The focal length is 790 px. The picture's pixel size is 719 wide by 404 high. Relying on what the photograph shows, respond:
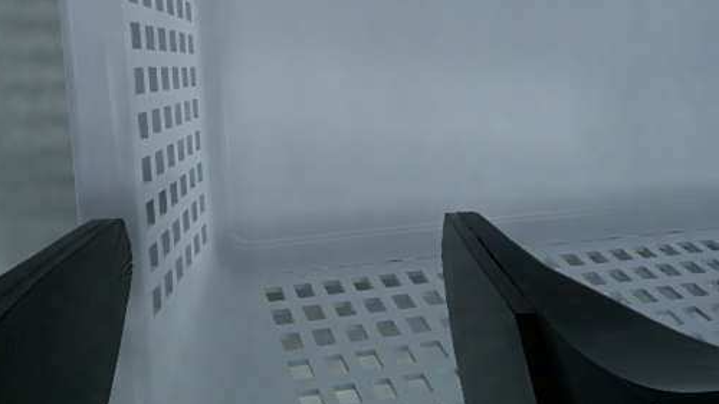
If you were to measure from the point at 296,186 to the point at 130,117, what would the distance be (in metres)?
0.12

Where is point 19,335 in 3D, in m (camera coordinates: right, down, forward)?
(-0.043, 0.017, 0.098)

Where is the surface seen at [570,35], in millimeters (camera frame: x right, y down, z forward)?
(83, -66, 316)

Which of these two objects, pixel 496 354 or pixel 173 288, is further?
pixel 173 288

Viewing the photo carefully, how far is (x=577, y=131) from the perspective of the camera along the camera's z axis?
323 millimetres

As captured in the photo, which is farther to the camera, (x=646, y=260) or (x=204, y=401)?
(x=646, y=260)

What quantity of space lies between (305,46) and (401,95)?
41mm

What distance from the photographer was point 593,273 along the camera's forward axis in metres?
0.30

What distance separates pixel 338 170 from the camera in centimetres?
29.4

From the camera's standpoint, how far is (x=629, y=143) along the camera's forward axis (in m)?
0.33

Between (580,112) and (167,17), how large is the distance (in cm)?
17.8

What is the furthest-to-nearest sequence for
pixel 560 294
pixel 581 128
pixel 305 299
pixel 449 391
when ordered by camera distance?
1. pixel 581 128
2. pixel 305 299
3. pixel 449 391
4. pixel 560 294

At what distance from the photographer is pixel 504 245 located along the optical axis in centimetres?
12.4

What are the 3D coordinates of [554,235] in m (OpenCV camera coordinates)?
(0.077, 0.013, 0.320)

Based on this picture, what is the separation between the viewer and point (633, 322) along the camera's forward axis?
92 millimetres

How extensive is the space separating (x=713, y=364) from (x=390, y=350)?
0.567 feet

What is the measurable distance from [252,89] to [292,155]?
0.03m

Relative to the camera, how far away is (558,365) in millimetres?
92

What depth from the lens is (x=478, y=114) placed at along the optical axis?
0.31 metres

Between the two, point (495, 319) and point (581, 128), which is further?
point (581, 128)

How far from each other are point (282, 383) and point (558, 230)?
0.14m

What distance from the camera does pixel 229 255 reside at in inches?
11.12

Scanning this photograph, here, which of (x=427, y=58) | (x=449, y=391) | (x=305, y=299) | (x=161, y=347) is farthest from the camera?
(x=427, y=58)
